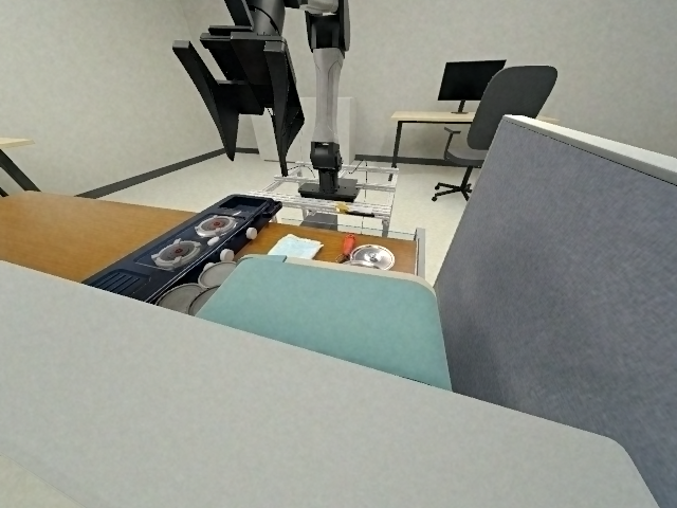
the spot at (209, 319) depth (from camera)	159 mm
the spot at (8, 473) depth (from camera)	702 mm
the spot at (326, 247) depth (from camera)	482 mm
the spot at (313, 288) depth (from camera)	181 mm
the spot at (254, 3) depth (from camera)	248 mm
the spot at (54, 386) depth (from camera)	71 mm
range to the spot at (190, 364)	76 mm
